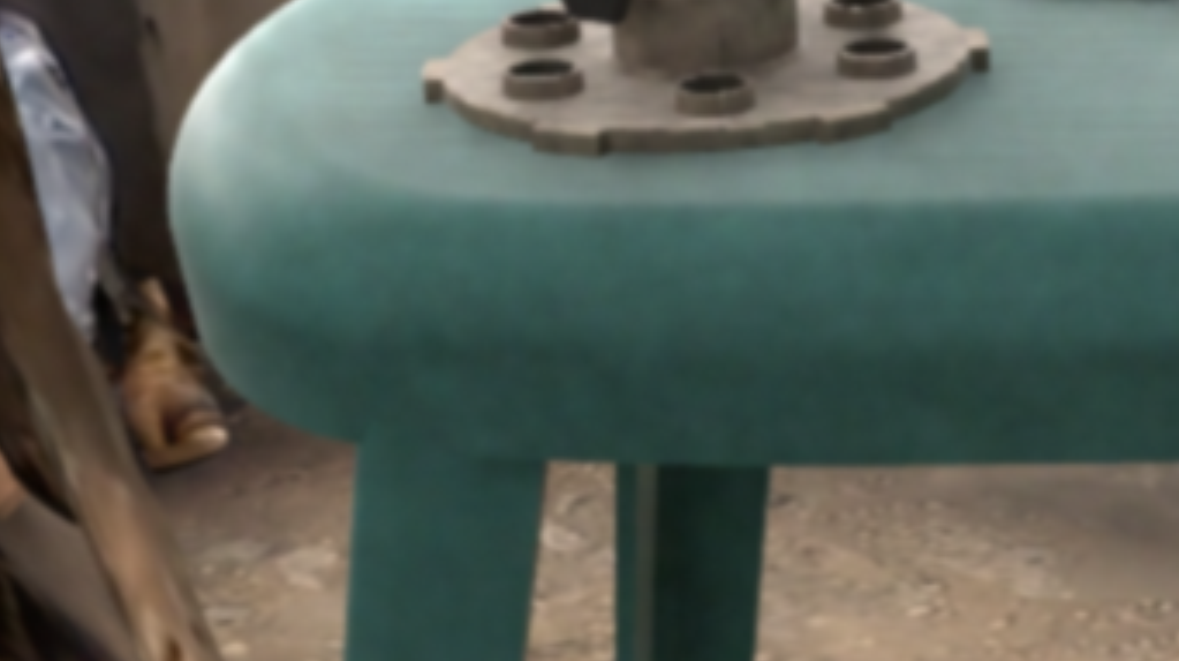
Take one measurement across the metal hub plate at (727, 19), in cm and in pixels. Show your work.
True size ≈ 12.8 cm
Edges: (425, 63), (985, 34)
Apparent size = √((985 - 425)² + (63 - 34)²) = 561 px
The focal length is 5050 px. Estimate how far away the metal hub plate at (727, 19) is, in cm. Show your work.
Depth = focal length · true size / apparent size = 5050 · 12.8 / 561 = 115.2 cm
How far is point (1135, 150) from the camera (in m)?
1.087
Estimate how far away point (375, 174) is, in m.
1.093
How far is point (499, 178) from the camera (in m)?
1.086
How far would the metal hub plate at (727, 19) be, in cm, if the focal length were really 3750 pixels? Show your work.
Depth = focal length · true size / apparent size = 3750 · 12.8 / 561 = 85.6 cm
